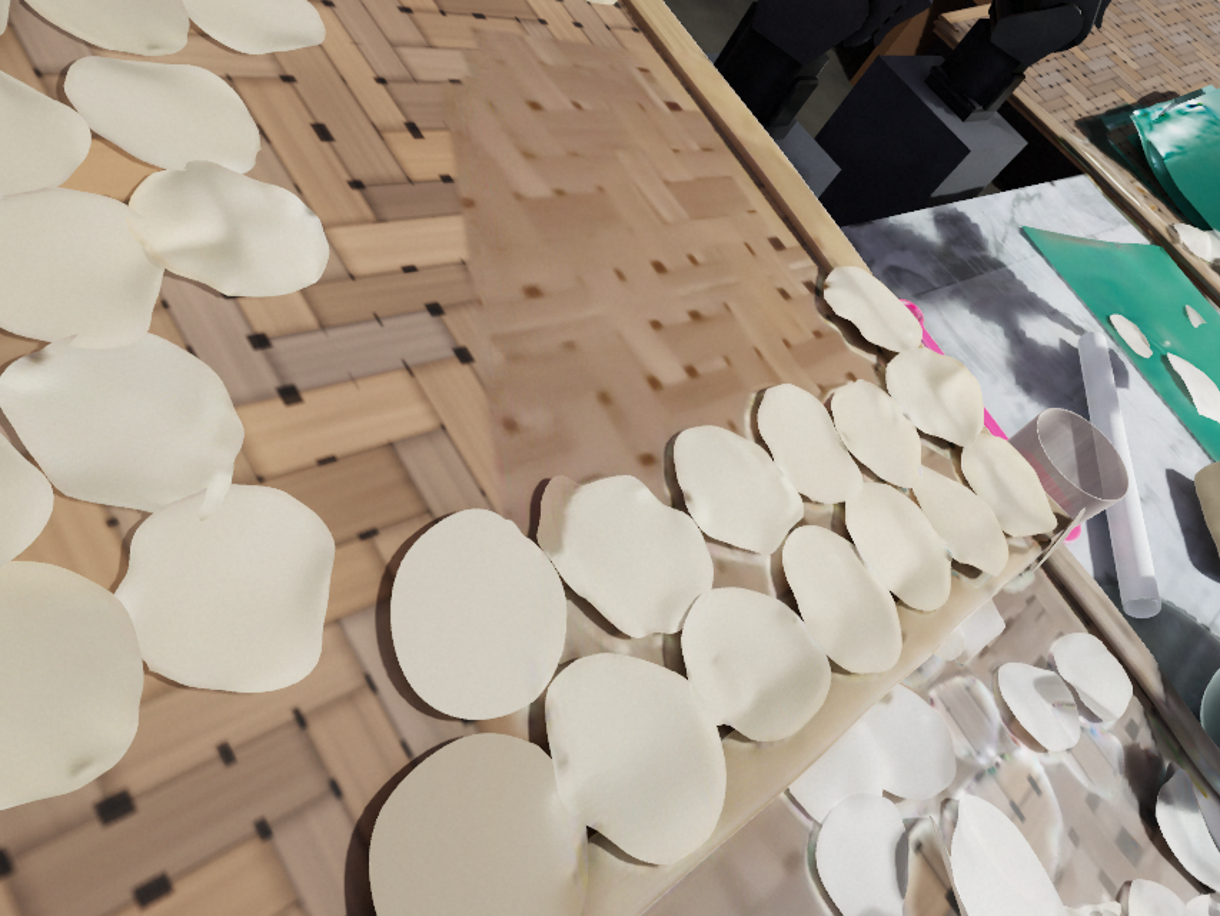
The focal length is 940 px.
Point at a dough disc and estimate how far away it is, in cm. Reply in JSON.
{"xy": [625, 782], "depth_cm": 27.1}
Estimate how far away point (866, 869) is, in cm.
32.1
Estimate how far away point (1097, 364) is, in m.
0.716
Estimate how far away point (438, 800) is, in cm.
24.1
